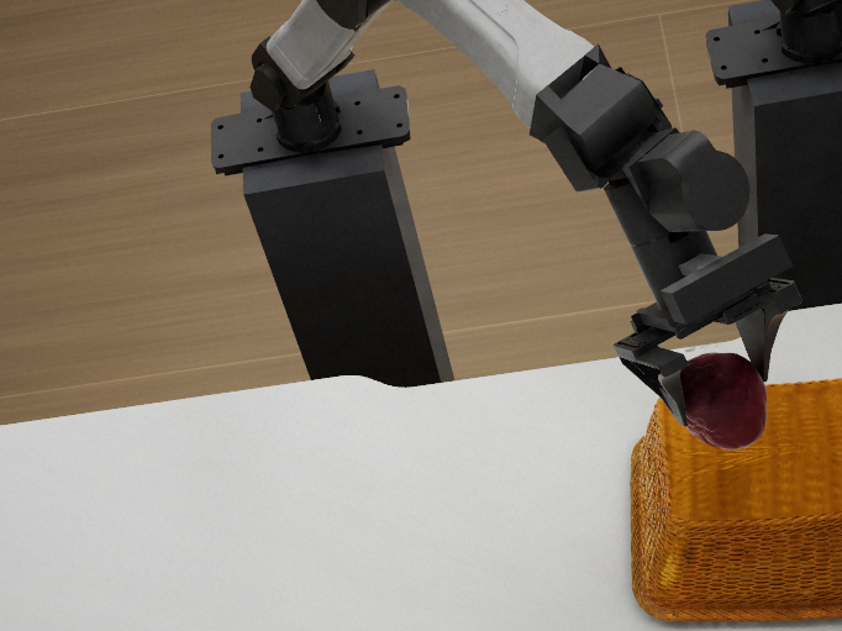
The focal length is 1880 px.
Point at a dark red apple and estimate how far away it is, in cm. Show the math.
Pixel: (721, 394)
Opposite edges: (723, 353), (723, 448)
Size in the image = 448 - 353 = 95 px
True size: about 7.5 cm
Distance = focal length * true size / size in the image = 1880 * 7.5 / 95 = 148.4 cm
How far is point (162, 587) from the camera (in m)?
1.700
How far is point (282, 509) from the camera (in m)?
1.729
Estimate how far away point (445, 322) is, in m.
2.821
